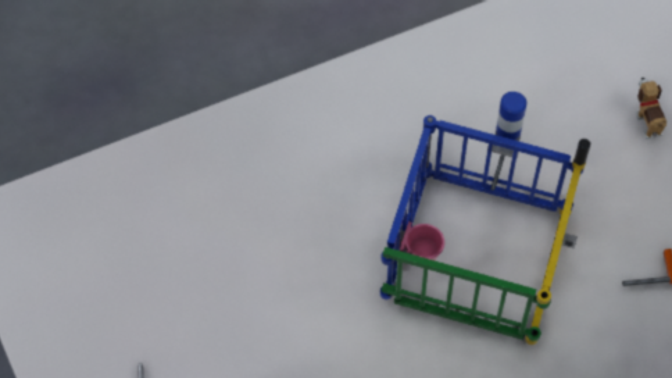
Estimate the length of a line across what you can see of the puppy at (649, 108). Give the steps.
True span ~ 6.6 cm
Edge pixels: (645, 78), (653, 131)
Apparent span = sqrt((653 - 645)**2 + (131 - 78)**2) = 54 px
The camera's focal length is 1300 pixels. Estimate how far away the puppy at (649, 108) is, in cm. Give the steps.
Distance from the camera = focal length * true span / apparent span = 1300 * 6.6 / 54 = 158.9 cm
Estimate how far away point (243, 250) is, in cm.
143.8
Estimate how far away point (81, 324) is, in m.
1.39
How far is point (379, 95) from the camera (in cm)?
154.1
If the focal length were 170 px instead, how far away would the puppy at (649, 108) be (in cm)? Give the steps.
Distance from the camera = focal length * true span / apparent span = 170 * 6.6 / 54 = 20.8 cm
